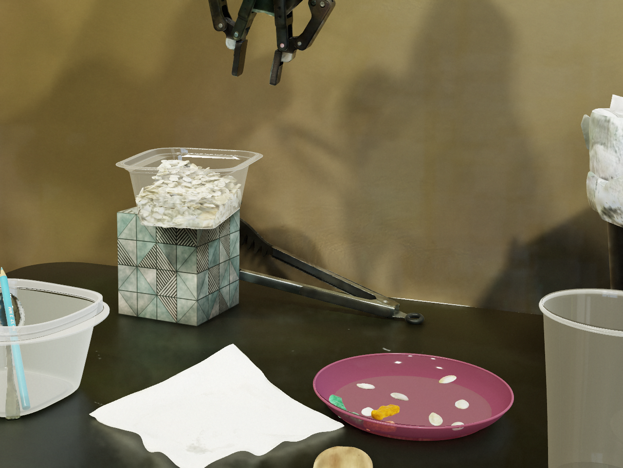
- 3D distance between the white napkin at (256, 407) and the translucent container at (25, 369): 8.2 inches.
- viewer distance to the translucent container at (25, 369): 30.9 inches.
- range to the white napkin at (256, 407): 32.9 inches.
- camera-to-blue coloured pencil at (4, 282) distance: 35.5 inches.
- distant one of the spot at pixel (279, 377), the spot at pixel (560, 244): The spot at pixel (560, 244).
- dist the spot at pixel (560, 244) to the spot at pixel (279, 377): 17.1 inches.
